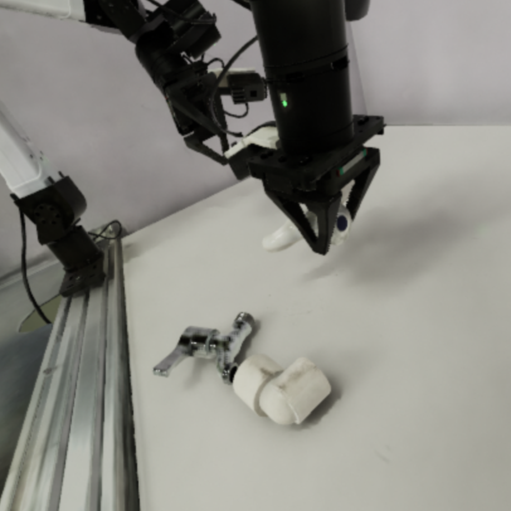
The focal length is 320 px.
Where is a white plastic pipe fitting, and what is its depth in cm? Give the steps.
Location: (263, 384)
Opposite edges: (251, 355), (309, 413)
Span in the image = √((309 − 251)² + (413 − 355)²) = 82 px
Real span ≈ 6.0 cm
Distance from the camera = focal length × real span ÷ span in the image = 320 × 6.0 ÷ 82 = 23.4 cm
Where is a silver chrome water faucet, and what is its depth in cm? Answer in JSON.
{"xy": [196, 336], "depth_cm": 30.5}
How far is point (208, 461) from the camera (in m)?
0.231
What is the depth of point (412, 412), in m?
0.214
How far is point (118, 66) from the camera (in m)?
0.655
